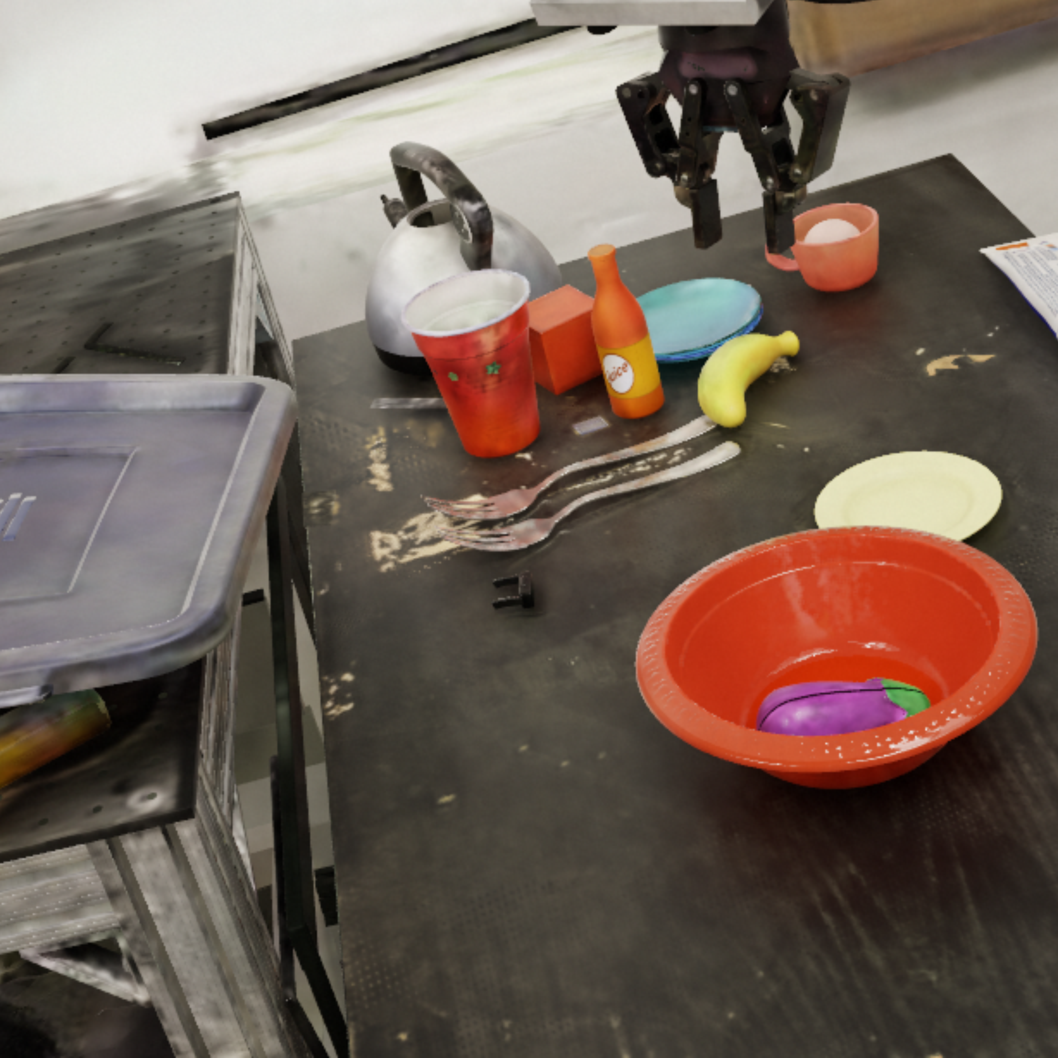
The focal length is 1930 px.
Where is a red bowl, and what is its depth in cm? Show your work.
Position in the image: (876, 581)
Edge pixels: (636, 657), (1033, 657)
Apparent span = 1033 - 636 = 397 px
Physical span ≈ 17.3 cm
Depth = focal length * physical span / apparent span = 1930 * 17.3 / 397 = 84.1 cm
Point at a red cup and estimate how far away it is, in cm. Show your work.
Position in the image: (491, 414)
Edge pixels: (463, 272), (477, 456)
Apparent span = sqrt((477 - 463)^2 + (456 - 272)^2) = 185 px
Physical span ≈ 11.4 cm
Depth = focal length * physical span / apparent span = 1930 * 11.4 / 185 = 118.9 cm
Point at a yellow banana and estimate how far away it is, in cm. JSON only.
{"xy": [724, 400], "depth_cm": 113.5}
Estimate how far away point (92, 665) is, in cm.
83.8
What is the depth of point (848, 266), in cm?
123.4
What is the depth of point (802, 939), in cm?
78.7
